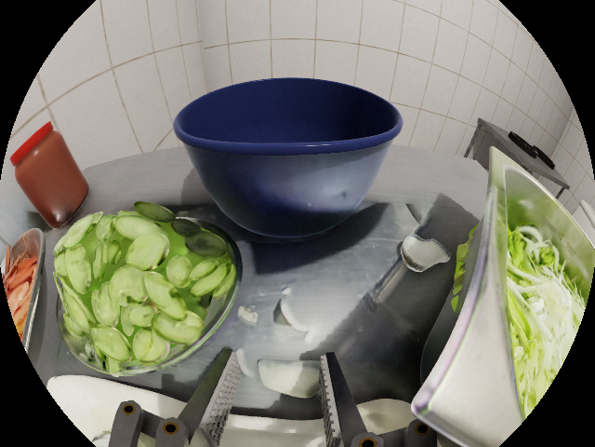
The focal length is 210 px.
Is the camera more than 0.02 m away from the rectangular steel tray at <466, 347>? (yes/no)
yes
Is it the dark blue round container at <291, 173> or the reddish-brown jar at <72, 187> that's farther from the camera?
the reddish-brown jar
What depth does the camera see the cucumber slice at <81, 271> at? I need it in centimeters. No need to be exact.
approximately 7 cm
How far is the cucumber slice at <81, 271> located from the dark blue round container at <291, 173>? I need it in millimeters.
approximately 140 mm
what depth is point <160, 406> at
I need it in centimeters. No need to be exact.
approximately 7 cm
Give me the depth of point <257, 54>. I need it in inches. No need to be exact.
approximately 36 in
